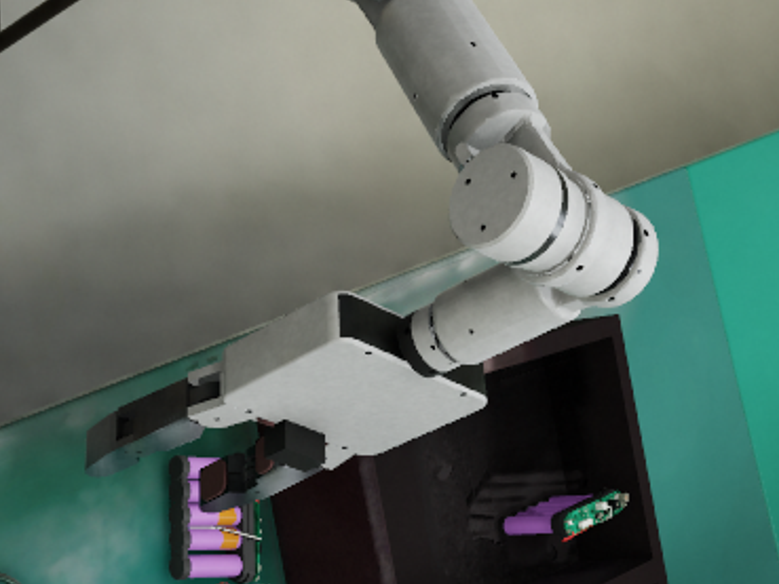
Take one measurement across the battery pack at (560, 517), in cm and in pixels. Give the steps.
Actual span: about 13.1 cm
Edges: (498, 527), (622, 508)
Apparent span = sqrt((622 - 498)^2 + (527 - 508)^2) = 125 px
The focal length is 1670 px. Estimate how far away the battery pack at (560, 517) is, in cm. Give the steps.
Distance = focal length * actual span / apparent span = 1670 * 13.1 / 125 = 175.0 cm
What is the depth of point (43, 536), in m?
1.335
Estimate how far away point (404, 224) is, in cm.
294.5
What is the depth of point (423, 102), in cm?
109.6
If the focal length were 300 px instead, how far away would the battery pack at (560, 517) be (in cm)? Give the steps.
Distance = focal length * actual span / apparent span = 300 * 13.1 / 125 = 31.4 cm
